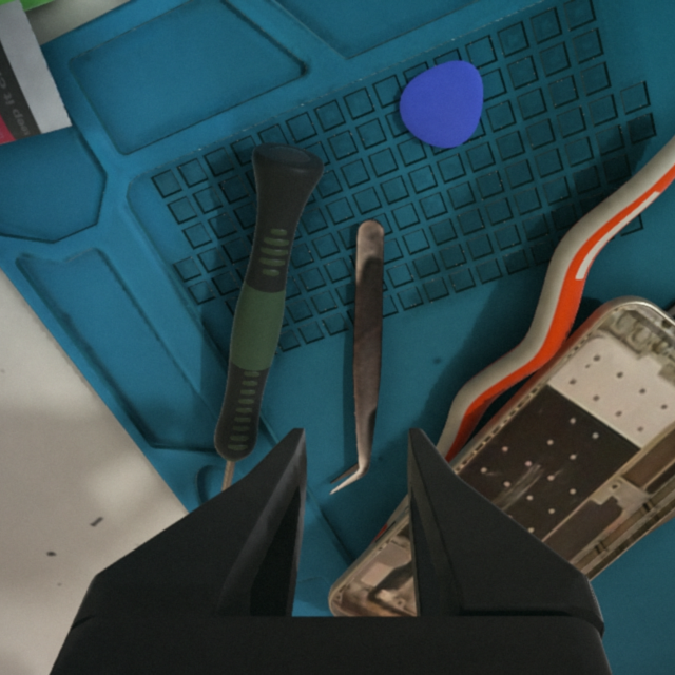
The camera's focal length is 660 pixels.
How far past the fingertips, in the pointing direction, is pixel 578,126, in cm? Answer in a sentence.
The gripper's remaining advance to be level with pixel 578,126 is 4.2 cm.
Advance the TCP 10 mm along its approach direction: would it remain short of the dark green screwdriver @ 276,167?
Yes
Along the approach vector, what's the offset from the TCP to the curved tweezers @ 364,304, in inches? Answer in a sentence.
The forward offset of the curved tweezers @ 364,304 from the gripper's fingertips along the tool axis is 1.6 in.
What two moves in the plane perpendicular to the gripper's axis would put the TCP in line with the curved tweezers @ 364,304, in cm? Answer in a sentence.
The in-plane displacement from the gripper axis to the curved tweezers @ 364,304 amounts to 0.1 cm right and 2.1 cm up.
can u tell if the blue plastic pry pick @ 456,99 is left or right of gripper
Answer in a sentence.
Relative to the gripper, the blue plastic pry pick @ 456,99 is on the right.
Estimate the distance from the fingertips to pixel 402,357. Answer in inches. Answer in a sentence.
The gap from the gripper tips to pixel 402,357 is around 1.7 in.
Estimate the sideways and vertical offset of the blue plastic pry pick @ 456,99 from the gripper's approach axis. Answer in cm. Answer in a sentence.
To center the blue plastic pry pick @ 456,99 on the tool axis, the gripper moves 2.5 cm right and 7.7 cm up.
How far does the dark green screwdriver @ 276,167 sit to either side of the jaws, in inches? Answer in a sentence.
The left/right displacement of the dark green screwdriver @ 276,167 relative to the tool tip is 0.7 in left.
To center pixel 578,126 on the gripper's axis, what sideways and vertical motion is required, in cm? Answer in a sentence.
The in-plane displacement from the gripper axis to pixel 578,126 amounts to 5.6 cm right and 7.1 cm up.
